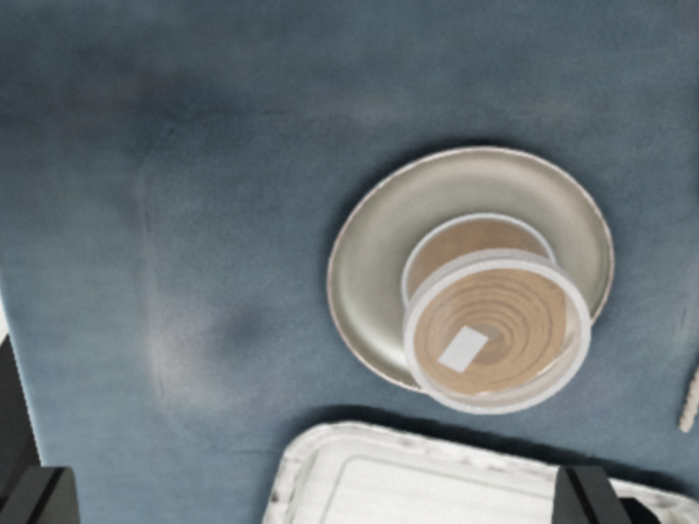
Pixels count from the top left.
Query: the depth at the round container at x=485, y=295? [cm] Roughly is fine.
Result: Depth: 35 cm.
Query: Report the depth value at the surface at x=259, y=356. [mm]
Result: Maybe 431 mm.
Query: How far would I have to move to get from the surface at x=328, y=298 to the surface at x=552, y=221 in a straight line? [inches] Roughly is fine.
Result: My estimate is 4 in.
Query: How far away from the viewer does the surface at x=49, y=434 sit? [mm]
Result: 454 mm.
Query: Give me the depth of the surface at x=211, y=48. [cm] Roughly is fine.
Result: Estimated at 35 cm.
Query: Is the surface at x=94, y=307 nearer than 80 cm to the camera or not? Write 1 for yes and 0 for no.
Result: 1
